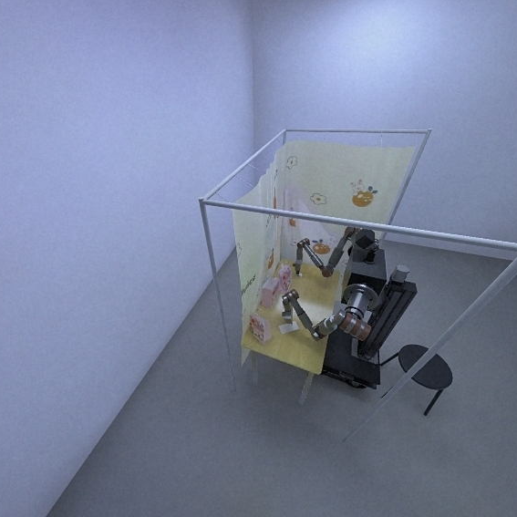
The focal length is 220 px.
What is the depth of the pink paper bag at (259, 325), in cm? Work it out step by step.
Physical size ~ 20.0 cm
Edges: (258, 315), (261, 342)
Apparent size = sqrt((261 - 258)**2 + (342 - 315)**2) = 27 px
Depth = focal length * physical size / apparent size = 220 * 20.0 / 27 = 163.0 cm
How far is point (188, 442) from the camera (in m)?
1.765
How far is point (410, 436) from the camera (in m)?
1.705
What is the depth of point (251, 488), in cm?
154.9
